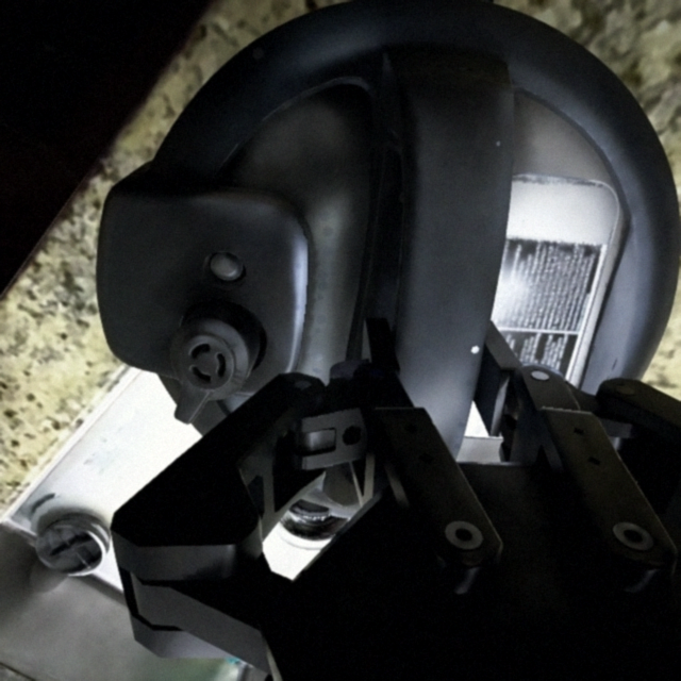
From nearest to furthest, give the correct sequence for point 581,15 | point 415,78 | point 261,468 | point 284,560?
point 261,468 → point 415,78 → point 581,15 → point 284,560

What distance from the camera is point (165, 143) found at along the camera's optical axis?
7.56 inches

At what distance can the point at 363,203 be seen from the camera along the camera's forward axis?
0.607 feet

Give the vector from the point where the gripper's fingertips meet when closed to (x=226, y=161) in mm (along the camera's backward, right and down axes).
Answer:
(-10, -69, -67)

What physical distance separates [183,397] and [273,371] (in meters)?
0.036

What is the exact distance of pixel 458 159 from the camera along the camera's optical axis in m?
0.147

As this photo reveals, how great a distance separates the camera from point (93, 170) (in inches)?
11.80

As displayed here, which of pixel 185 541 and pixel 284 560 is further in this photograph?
pixel 284 560

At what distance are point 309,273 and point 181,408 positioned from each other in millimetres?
67

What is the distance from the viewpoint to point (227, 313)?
0.181 meters

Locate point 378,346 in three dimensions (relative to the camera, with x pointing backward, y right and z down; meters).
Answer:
(-0.148, 0.011, 0.002)

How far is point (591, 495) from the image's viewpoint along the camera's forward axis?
0.083 meters

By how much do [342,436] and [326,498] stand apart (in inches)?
5.01

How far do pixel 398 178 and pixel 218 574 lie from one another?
0.137 meters

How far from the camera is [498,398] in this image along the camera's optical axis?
13.9cm

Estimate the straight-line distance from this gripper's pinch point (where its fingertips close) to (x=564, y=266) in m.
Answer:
0.069

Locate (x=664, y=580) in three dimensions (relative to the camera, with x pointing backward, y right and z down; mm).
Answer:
(-72, 45, 34)

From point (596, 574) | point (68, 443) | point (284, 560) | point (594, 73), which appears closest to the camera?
point (596, 574)

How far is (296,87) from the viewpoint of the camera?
6.87 inches

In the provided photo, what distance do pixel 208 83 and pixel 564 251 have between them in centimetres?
14.6

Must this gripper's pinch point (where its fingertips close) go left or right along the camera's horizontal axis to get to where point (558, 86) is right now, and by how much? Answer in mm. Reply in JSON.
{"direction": "right", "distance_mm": 46}

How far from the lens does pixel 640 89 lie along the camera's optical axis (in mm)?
280

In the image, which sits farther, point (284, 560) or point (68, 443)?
point (284, 560)

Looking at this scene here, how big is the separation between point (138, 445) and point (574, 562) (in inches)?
22.11

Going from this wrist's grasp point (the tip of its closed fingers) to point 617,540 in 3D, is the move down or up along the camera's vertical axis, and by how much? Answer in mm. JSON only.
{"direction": "down", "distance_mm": 26}

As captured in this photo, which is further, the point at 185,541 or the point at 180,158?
the point at 180,158

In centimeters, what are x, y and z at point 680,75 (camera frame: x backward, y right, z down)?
(-27.7, 18.4, -14.4)
